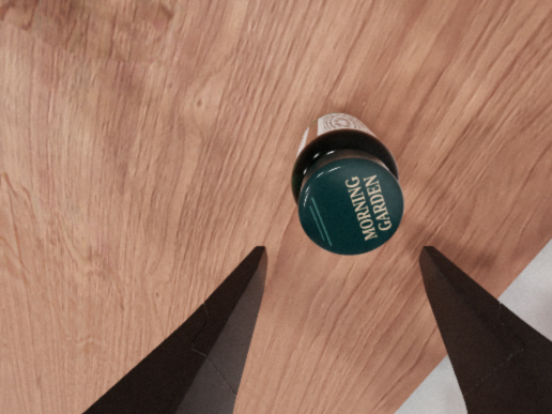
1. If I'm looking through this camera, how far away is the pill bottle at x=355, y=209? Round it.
From the viewpoint of this photo, the pill bottle at x=355, y=209 is 0.10 m away.
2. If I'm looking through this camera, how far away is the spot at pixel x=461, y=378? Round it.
From the viewpoint of this photo, the spot at pixel x=461, y=378 is 0.09 m away.
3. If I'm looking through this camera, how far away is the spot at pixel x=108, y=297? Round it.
From the viewpoint of this photo, the spot at pixel x=108, y=297 is 0.28 m away.
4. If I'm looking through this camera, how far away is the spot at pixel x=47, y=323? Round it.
From the viewpoint of this photo, the spot at pixel x=47, y=323 is 0.31 m away.
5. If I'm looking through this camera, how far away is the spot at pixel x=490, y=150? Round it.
From the viewpoint of this photo, the spot at pixel x=490, y=150 is 0.17 m away.
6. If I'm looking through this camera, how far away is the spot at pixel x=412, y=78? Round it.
From the viewpoint of this photo, the spot at pixel x=412, y=78 is 0.17 m away.
